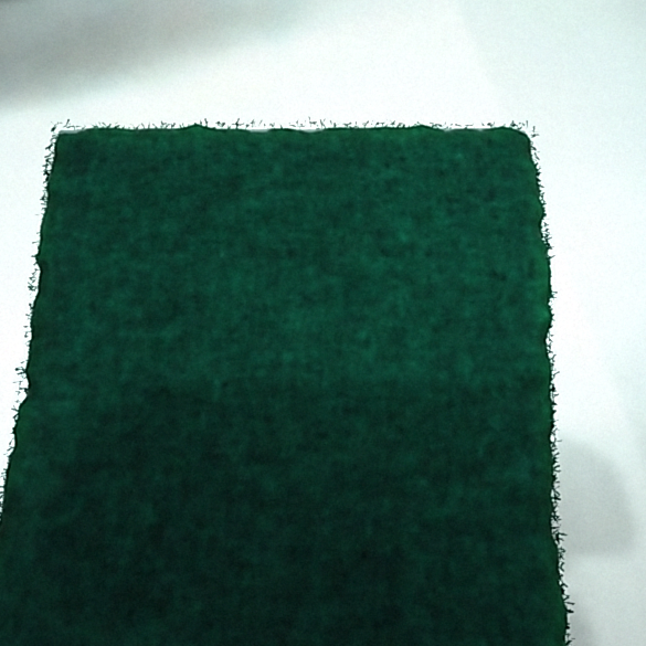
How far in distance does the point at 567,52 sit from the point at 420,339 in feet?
0.57

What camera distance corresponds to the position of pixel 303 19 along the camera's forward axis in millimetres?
244

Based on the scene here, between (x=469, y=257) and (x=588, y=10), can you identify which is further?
(x=588, y=10)

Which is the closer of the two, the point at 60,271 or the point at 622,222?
the point at 60,271

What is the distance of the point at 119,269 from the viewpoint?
108 millimetres

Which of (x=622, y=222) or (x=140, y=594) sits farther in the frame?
(x=622, y=222)

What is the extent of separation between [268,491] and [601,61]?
196 millimetres

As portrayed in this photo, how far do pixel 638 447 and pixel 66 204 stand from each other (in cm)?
13.8

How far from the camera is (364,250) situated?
108mm

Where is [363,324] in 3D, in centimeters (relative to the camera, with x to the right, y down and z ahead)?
(0.5, 0.0, 10.3)

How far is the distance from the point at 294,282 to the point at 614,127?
6.22 inches

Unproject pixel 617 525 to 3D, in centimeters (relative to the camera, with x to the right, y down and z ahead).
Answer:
(6.5, 4.5, 17.9)

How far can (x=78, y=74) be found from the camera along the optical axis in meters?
0.23

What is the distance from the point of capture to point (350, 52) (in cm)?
23.9

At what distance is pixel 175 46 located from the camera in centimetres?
23.7

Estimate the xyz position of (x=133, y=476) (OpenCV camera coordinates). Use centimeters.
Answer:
(-2.2, 1.8, 9.6)

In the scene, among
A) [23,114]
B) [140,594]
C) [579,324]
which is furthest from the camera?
[23,114]

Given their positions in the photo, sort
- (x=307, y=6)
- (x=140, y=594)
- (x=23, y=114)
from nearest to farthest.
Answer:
(x=140, y=594)
(x=23, y=114)
(x=307, y=6)

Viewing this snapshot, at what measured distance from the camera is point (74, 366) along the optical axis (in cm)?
10.2

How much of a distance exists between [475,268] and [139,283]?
43mm

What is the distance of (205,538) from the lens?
9.2 cm

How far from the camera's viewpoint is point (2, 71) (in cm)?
23.1
